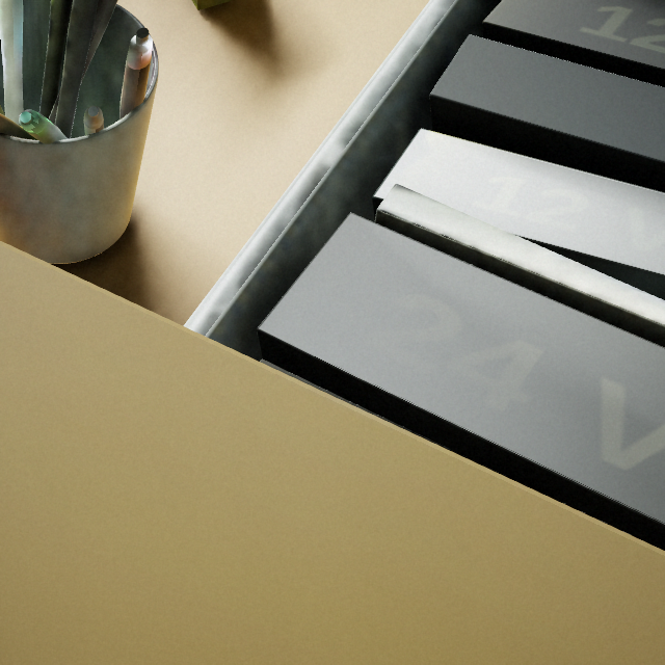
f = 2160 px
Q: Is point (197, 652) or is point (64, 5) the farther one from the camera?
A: Point (64, 5).
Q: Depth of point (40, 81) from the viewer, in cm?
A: 83.4 cm.
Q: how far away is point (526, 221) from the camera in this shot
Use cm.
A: 66.9 cm.
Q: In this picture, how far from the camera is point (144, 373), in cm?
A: 43.2 cm.
